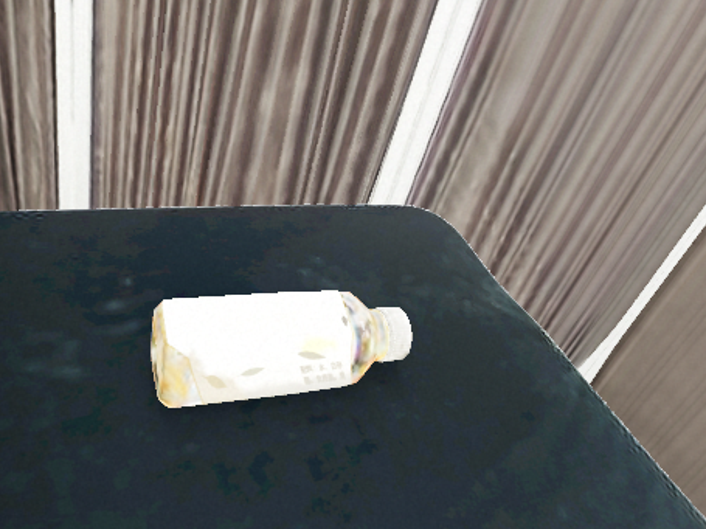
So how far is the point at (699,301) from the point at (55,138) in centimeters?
115.6 centimetres.
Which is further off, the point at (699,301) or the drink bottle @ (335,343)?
The point at (699,301).
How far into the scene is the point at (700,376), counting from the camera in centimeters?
106.5 centimetres.
